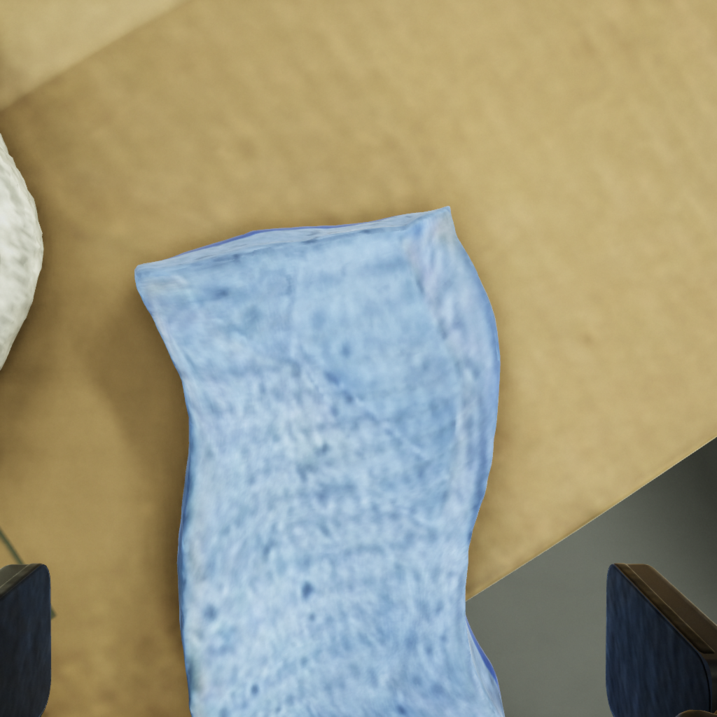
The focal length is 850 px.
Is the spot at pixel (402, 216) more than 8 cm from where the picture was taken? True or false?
true
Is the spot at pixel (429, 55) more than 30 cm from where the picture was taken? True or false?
false
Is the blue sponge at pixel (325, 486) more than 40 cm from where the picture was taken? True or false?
false
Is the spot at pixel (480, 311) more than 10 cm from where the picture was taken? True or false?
true
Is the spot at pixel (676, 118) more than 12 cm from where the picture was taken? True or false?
true
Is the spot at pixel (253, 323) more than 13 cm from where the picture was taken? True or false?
true
